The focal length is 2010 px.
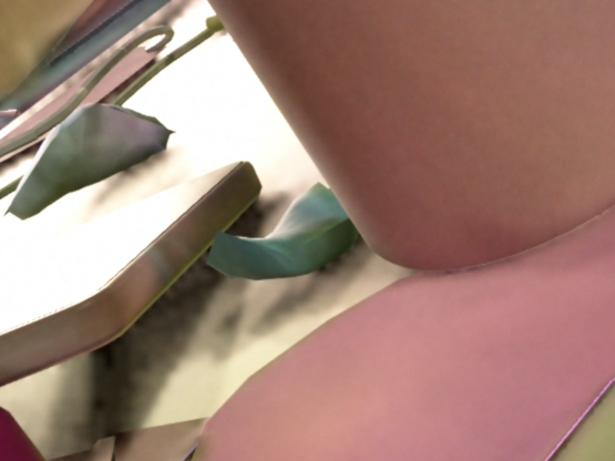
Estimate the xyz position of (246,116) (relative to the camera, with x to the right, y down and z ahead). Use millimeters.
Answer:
(-19, -36, 630)

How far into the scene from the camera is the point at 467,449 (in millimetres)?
330

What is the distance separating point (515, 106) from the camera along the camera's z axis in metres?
0.393

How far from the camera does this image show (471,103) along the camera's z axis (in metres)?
0.393

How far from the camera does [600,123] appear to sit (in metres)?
0.390

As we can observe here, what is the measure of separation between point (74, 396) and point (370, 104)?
130 millimetres

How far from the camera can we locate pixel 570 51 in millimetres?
397

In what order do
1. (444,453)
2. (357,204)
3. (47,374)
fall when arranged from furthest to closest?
1. (47,374)
2. (357,204)
3. (444,453)

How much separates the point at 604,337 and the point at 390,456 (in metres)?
0.042

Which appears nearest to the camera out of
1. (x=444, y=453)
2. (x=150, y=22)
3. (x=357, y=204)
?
(x=444, y=453)

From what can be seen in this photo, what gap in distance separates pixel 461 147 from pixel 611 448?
103 mm

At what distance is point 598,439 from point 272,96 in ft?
0.482

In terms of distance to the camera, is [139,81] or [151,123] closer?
[151,123]

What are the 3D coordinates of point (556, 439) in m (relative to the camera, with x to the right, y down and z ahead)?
(0.039, 0.033, 0.314)

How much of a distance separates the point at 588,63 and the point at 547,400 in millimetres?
93

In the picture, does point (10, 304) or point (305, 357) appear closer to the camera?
point (305, 357)

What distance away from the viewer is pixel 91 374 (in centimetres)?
49.4

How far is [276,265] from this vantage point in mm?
435

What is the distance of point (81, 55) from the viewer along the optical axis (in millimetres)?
851

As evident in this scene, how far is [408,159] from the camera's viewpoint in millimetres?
398

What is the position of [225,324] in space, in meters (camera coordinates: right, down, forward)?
(-0.019, 0.022, 0.466)

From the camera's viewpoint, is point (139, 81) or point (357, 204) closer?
point (357, 204)

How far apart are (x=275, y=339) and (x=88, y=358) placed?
0.087 meters
